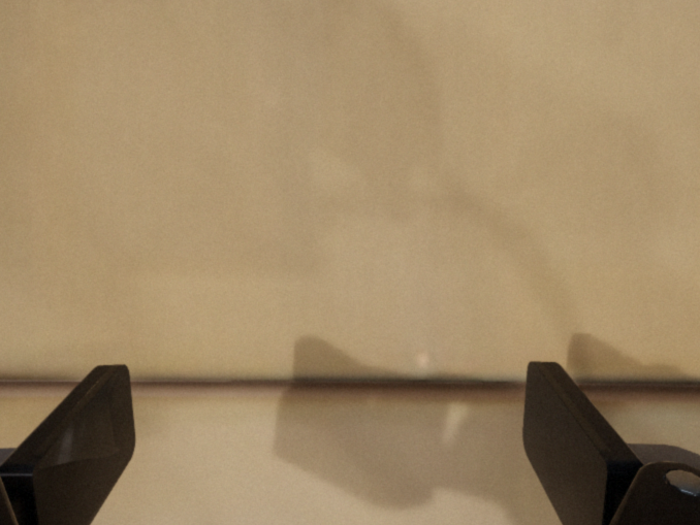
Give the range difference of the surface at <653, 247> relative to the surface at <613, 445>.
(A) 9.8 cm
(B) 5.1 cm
A
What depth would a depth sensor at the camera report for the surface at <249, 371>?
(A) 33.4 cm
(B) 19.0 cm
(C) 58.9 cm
B
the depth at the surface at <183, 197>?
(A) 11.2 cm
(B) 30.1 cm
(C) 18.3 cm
C
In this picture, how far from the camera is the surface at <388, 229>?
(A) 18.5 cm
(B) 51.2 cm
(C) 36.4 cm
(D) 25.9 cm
A
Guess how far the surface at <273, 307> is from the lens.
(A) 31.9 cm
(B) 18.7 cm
B
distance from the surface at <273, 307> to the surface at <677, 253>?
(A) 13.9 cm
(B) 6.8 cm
A
